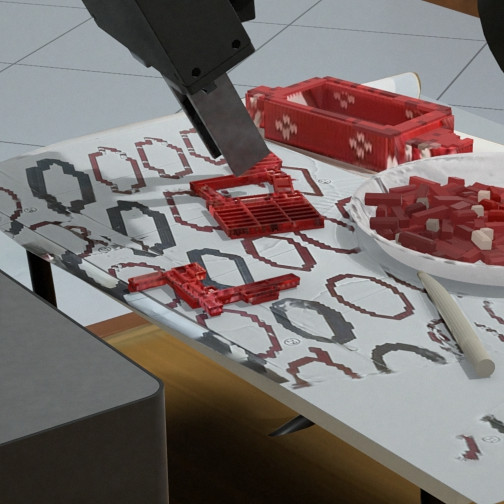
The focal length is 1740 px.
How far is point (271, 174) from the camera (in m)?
1.064
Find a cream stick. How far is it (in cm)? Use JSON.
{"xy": [485, 363], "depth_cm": 81.6}
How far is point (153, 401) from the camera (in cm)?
64.9
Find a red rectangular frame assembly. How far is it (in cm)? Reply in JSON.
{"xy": [392, 121], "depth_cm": 113.7}
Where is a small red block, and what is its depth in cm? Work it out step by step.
Position in the image: (393, 224)
Edge pixels: (369, 223), (398, 223)
Span in pixels = 398 - 369 = 29 px
Physical span ~ 1.6 cm
Depth = focal length * physical span / span in pixels = 1740 * 1.6 / 29 = 96.0 cm
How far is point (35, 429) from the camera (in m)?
0.626
